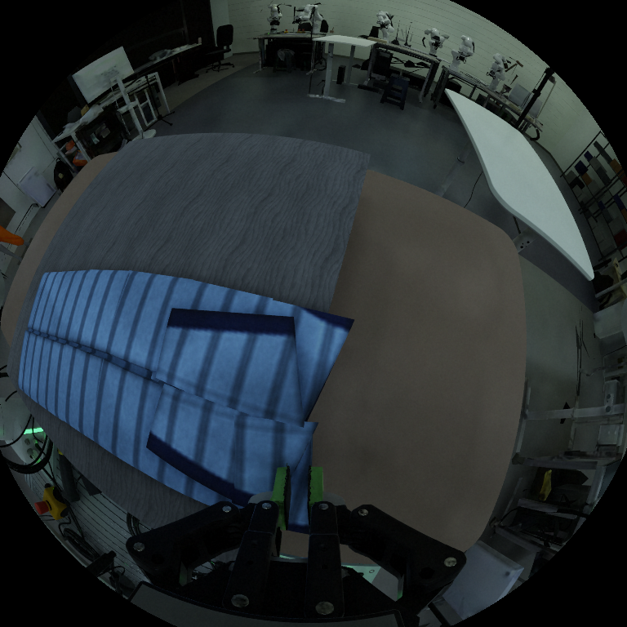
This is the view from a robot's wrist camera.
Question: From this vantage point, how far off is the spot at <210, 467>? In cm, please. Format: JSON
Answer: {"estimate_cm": 12.7}

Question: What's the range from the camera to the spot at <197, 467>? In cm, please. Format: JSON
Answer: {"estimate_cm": 12.6}

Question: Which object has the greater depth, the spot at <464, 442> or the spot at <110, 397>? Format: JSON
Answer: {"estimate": "spot at <464, 442>"}

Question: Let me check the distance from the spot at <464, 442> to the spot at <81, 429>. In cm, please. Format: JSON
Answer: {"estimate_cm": 43.3}

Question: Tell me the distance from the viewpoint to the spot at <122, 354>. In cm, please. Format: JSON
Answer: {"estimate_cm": 14.9}

